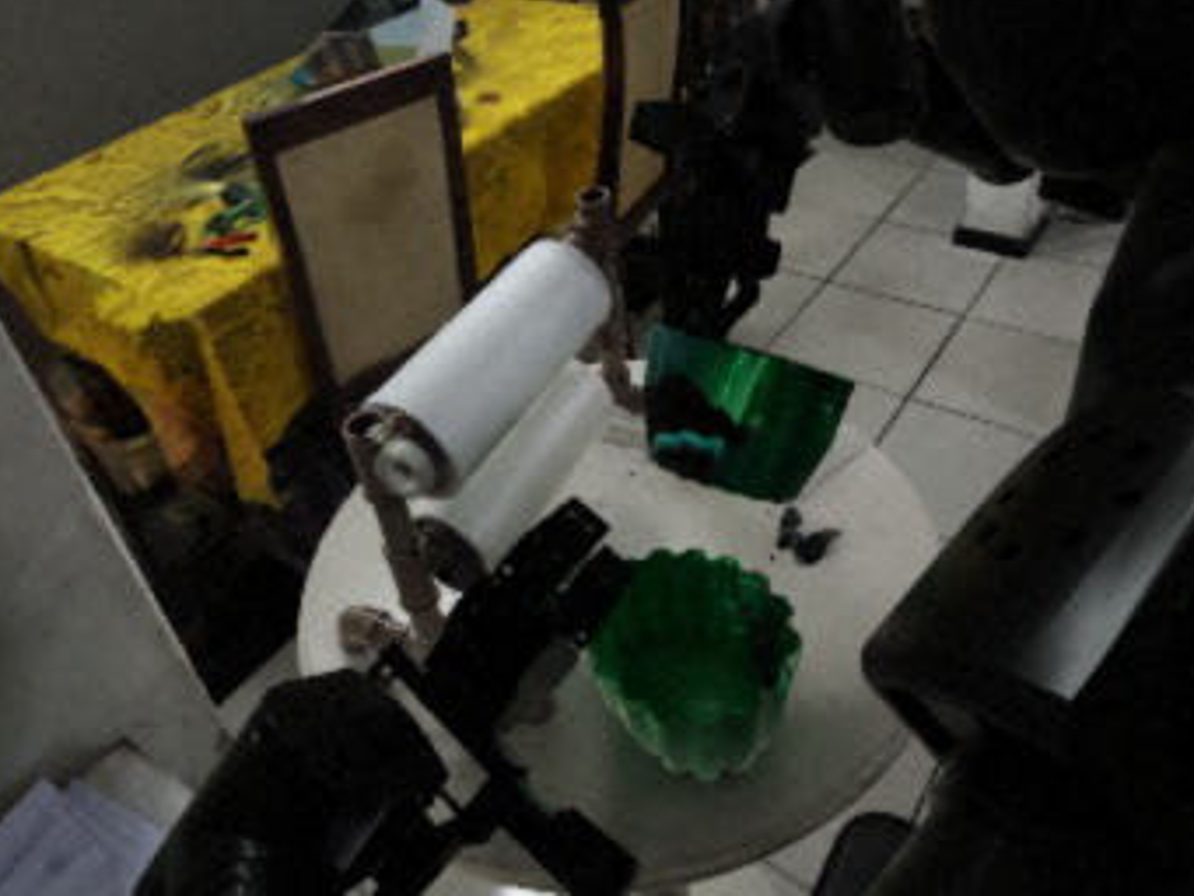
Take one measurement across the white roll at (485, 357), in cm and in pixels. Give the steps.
Real size ≈ 9.4 cm
Edges: (450, 322), (532, 404)
Size in pixels = √((532 - 450)² + (404 - 322)²) = 116 px
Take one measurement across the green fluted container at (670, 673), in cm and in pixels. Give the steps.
Real size ≈ 15.7 cm
Edges: (651, 755), (738, 567)
Size in pixels = √((738 - 651)² + (755 - 567)²) = 207 px
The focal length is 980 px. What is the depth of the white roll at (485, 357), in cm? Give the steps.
Distance = focal length × real size / size in pixels = 980 × 9.4 / 116 = 79.4 cm
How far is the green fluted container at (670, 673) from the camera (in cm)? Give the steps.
Distance = focal length × real size / size in pixels = 980 × 15.7 / 207 = 74.3 cm
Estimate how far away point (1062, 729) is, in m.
0.21
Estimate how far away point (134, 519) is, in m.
1.84
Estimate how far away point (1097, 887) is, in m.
0.22
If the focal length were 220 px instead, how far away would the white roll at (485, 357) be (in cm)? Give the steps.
Distance = focal length × real size / size in pixels = 220 × 9.4 / 116 = 17.8 cm
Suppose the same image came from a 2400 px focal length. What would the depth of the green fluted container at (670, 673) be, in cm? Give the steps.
Distance = focal length × real size / size in pixels = 2400 × 15.7 / 207 = 182.0 cm
